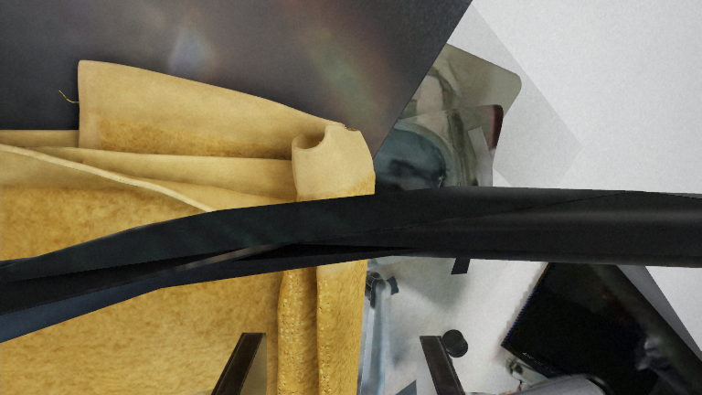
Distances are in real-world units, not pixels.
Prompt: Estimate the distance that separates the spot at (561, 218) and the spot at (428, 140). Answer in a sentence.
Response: The Euclidean distance from the spot at (561, 218) to the spot at (428, 140) measures 54.6 centimetres.

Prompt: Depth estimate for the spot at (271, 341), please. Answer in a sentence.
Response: The photo places the spot at (271, 341) at a depth of 17.4 centimetres.

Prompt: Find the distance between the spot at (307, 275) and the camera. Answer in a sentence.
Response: Seen from the camera, the spot at (307, 275) lies at a depth of 16.2 centimetres.

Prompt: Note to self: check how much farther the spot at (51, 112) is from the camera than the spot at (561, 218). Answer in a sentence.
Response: The depth gap between the spot at (561, 218) and the farther spot at (51, 112) is 12.1 centimetres.

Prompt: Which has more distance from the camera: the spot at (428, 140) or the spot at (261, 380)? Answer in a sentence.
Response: Ranking the spot at (261, 380) and the spot at (428, 140) by depth, the farther comes out as the spot at (428, 140).

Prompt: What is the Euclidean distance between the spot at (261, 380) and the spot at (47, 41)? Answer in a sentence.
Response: The vector from the spot at (261, 380) to the spot at (47, 41) has a length of 12.8 centimetres.

